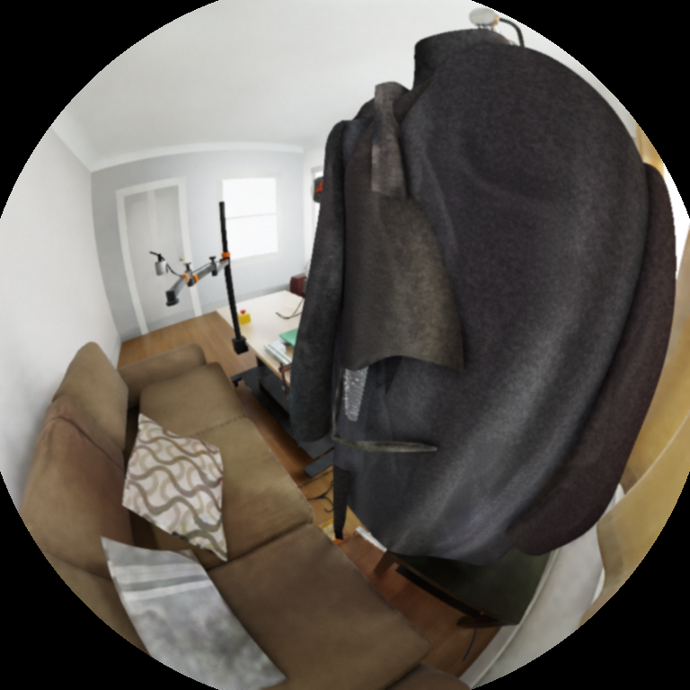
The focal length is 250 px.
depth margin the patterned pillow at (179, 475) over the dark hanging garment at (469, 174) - 43.3 cm
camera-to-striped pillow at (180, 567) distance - 41.4 cm
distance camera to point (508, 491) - 27.3 cm
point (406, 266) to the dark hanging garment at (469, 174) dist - 11.8 cm
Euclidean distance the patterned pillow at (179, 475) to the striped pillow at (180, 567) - 30.5 cm
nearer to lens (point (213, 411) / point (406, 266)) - point (406, 266)
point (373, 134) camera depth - 22.7 cm
